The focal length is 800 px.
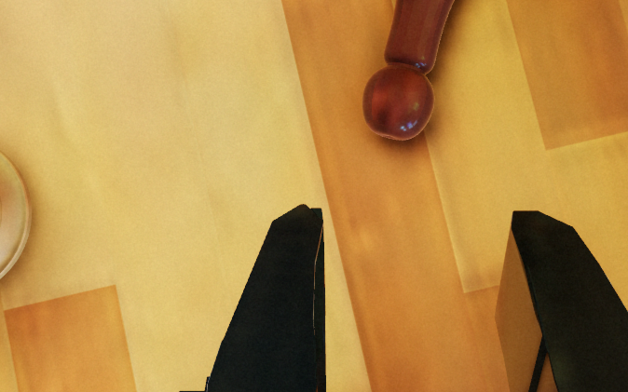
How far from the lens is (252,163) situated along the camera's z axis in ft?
0.707

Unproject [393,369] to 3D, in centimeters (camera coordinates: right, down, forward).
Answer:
(2.1, 4.5, 20.9)

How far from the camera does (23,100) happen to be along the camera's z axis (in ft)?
0.723

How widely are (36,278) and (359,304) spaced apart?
0.086m

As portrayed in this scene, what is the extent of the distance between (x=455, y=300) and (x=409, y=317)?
1.3 centimetres

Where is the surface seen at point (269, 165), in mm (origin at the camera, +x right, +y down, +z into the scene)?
(-12, -8, 215)

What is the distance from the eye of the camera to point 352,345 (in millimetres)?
210

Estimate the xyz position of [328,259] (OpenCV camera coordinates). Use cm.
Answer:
(0.4, 1.7, 21.2)

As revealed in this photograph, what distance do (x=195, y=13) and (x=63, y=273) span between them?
78 millimetres

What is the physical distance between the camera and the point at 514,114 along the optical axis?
212 millimetres

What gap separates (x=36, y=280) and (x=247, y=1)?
0.094 meters

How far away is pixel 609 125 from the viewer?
211 millimetres

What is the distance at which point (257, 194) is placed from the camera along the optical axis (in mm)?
215

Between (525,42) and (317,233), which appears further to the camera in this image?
(525,42)

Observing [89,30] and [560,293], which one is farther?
[89,30]

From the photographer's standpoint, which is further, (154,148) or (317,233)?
(154,148)

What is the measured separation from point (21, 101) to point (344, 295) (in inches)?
4.02

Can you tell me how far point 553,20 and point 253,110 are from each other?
0.085 metres

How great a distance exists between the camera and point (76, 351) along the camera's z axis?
214 mm

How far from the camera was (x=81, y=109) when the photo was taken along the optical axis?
0.219 meters

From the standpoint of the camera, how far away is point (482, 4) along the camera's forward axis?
215 mm
